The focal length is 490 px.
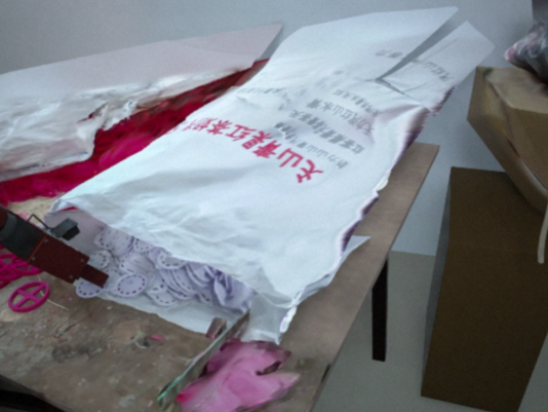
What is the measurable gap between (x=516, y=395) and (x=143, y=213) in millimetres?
1094

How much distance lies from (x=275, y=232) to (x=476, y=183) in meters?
0.755

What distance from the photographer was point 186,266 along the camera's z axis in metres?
0.792

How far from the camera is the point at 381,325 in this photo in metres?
1.420

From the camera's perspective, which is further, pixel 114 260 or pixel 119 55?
pixel 119 55

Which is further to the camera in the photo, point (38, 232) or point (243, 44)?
point (243, 44)

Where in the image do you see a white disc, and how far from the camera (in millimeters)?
(137, 286), 804 millimeters

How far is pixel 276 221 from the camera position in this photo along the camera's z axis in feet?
2.460

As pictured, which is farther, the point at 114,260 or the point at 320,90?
the point at 320,90

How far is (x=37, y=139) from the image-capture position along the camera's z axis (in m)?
1.036

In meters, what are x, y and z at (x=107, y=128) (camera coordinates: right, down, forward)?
(-0.392, -0.181, 1.157)

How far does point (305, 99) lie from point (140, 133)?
0.428 meters

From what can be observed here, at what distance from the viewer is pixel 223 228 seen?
747mm

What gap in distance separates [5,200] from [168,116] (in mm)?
404

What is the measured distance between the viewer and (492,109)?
1.050m

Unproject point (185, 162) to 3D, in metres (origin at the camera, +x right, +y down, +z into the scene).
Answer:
(-0.149, -0.073, 0.827)

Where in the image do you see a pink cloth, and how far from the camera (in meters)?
(209,397), 0.620 meters

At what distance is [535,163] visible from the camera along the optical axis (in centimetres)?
101.5

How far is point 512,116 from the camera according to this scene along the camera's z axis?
0.972m
